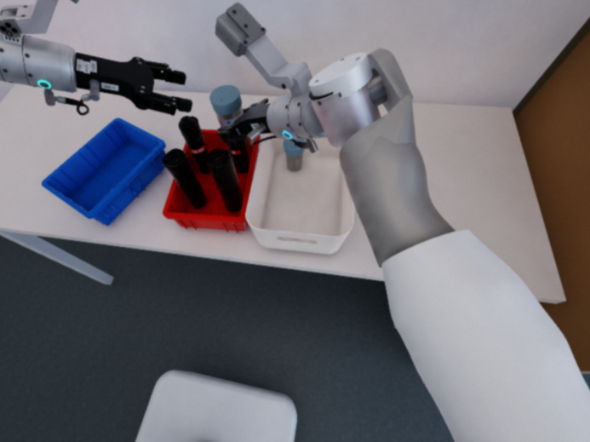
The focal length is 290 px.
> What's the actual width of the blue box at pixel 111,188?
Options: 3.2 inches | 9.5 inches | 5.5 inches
9.5 inches
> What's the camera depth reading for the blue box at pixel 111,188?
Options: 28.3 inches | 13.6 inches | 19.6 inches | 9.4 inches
28.3 inches
